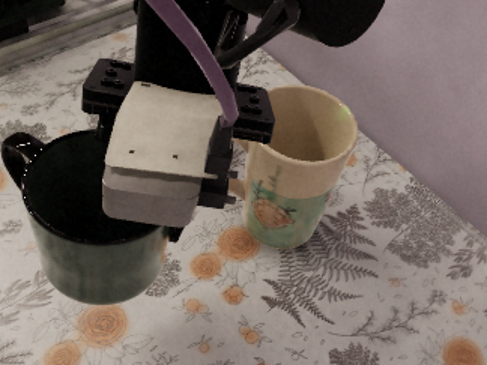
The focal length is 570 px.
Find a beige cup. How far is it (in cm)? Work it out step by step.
Location: (313, 144)
Endpoints: (249, 232), (320, 90)
Span in the image = √((320 - 249)² + (232 - 90)²) = 159 px
Actual span ≈ 15.1 cm
Distance from the camera = focal length × actual span / span in the image = 570 × 15.1 / 159 = 54.1 cm
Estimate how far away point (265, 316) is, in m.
0.518
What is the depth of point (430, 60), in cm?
57.5
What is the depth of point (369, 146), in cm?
66.5
